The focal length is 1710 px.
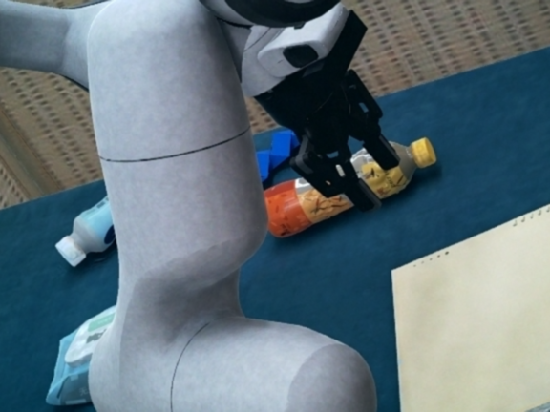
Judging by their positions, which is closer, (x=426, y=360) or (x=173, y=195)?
(x=173, y=195)

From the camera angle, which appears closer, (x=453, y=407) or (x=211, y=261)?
(x=211, y=261)

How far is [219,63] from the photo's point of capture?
1.183 m

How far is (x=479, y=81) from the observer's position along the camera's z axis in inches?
81.05

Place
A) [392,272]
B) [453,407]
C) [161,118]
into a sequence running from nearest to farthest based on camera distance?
[161,118]
[453,407]
[392,272]

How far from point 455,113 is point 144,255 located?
897 mm

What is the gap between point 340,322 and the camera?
6.037 ft

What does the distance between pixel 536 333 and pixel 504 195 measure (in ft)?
0.798

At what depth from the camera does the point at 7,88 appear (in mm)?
2723

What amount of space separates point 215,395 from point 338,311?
665 millimetres

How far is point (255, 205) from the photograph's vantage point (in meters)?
1.211

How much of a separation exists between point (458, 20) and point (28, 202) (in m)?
0.674

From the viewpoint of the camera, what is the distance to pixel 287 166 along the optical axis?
2.132 meters

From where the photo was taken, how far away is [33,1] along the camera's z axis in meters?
2.612

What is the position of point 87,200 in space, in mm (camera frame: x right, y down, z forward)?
(-254, -7, 2323)

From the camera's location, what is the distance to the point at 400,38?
99.99 inches

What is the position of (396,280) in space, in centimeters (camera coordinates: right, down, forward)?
(13.1, 8.0, 183.4)

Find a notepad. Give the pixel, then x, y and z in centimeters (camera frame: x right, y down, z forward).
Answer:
(484, 343), at (20.7, 13.6, 168.7)
